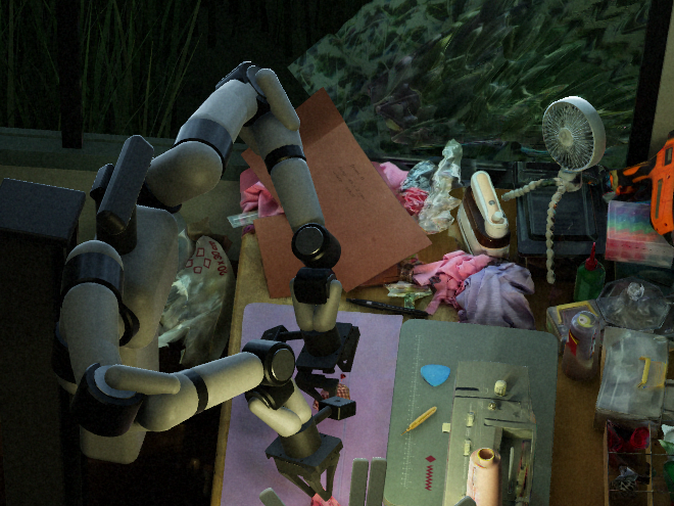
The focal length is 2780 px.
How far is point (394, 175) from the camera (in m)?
4.784
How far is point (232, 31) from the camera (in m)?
6.231
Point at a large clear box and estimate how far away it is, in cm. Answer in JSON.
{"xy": [642, 367], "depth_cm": 450.0}
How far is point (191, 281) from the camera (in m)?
4.797
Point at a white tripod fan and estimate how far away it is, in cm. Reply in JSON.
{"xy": [581, 151], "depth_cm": 458.4}
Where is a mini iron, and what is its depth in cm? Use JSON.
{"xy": [488, 220], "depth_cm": 466.0}
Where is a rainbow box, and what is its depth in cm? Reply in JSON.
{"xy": [622, 238], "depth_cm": 459.9}
